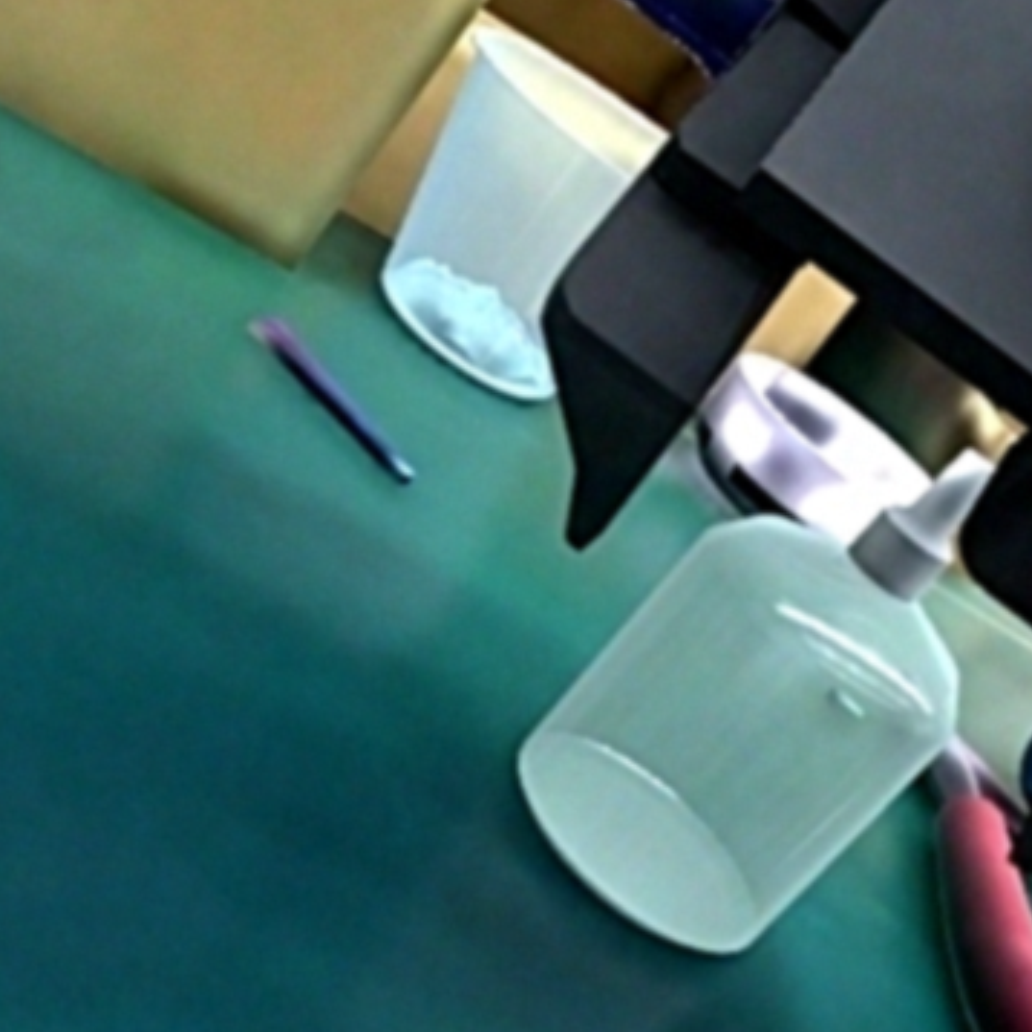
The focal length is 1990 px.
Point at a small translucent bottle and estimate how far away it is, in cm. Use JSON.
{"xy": [658, 745], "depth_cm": 27.8}
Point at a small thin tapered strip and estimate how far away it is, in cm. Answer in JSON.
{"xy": [307, 376], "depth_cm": 37.8}
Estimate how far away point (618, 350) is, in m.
0.208
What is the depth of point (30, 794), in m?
0.231
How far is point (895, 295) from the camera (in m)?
0.185
